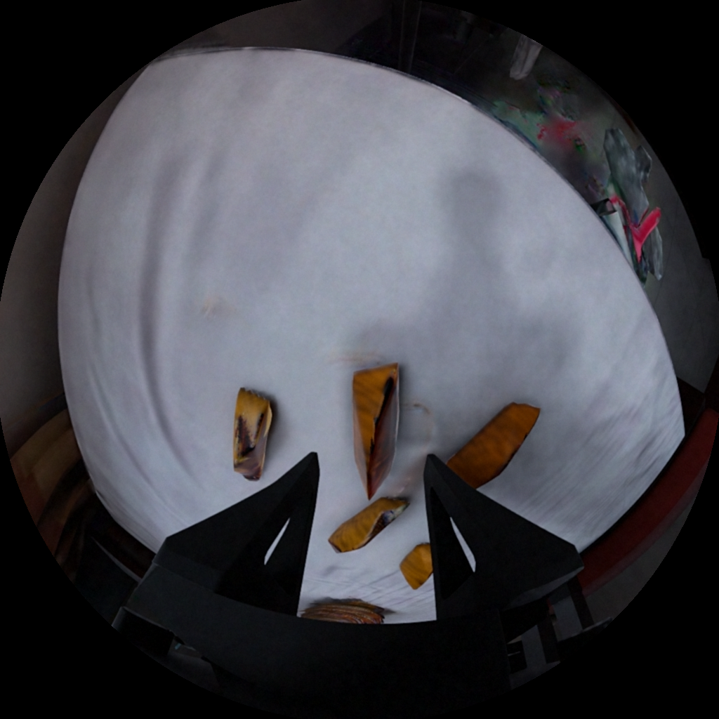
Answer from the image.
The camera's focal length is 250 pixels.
1. Along the viewing direction, how far away is the elongated amber-brown chunk at column 380, row 449?
[a] 0.125 m
[b] 0.064 m
[a]
2. Along the viewing direction, how far away is the surface at column 242, row 456?
[a] 0.037 m
[b] 0.020 m
[c] 0.131 m
[d] 0.070 m
[c]
3. Along the viewing direction, how far away is the surface at column 265, row 444?
[a] 0.158 m
[b] 0.058 m
[c] 0.096 m
[a]
4. Along the viewing direction, how far away is the faceted amber-brown chunk at column 417, row 563?
[a] 0.352 m
[b] 0.184 m
[b]
5. Along the viewing direction, how far away is the surface at column 418, row 569?
[a] 0.181 m
[b] 0.357 m
[a]
6. Along the viewing direction, how far away is the surface at column 295, row 553?
[a] 0.073 m
[b] 0.038 m
[a]
7. Seen from the camera, which is farther off, the surface at column 224, row 574 or the surface at column 339, row 548?
[a] the surface at column 224, row 574
[b] the surface at column 339, row 548
[b]
8. I'd like the distance from the camera to the surface at column 431, row 501.
[a] 0.047 m
[b] 0.088 m
[c] 0.025 m
[b]
